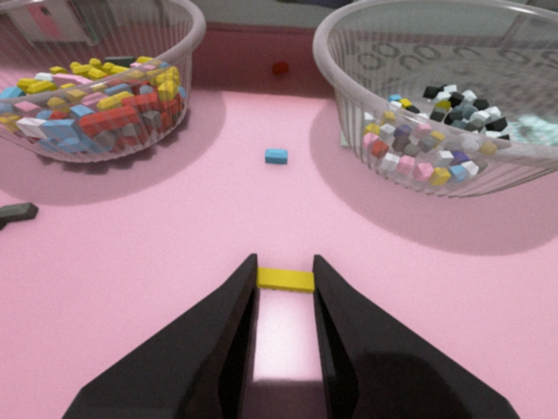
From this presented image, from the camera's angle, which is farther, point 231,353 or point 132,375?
point 231,353

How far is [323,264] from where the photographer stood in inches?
3.77

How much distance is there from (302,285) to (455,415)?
73 millimetres

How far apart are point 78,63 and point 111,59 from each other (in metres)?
0.024

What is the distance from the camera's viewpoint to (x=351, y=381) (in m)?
0.081

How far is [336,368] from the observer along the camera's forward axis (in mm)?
83

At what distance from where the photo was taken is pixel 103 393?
0.038 metres

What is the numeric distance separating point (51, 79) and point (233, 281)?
21.4 centimetres

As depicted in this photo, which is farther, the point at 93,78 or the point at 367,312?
the point at 93,78

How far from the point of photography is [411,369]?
1.72 inches

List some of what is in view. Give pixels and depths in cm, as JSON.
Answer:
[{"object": "small yellow block", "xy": [289, 280], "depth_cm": 10.8}, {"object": "small blue block", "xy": [275, 159], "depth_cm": 15.6}]

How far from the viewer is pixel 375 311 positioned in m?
0.063

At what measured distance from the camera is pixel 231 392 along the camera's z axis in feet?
0.260

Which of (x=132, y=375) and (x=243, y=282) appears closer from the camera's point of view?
(x=132, y=375)

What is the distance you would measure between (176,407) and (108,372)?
16mm

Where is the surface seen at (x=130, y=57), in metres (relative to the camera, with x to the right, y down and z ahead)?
(-0.125, -0.128, 0.199)

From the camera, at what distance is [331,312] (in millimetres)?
75

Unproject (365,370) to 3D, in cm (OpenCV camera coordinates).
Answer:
(1.8, 3.3, 4.9)
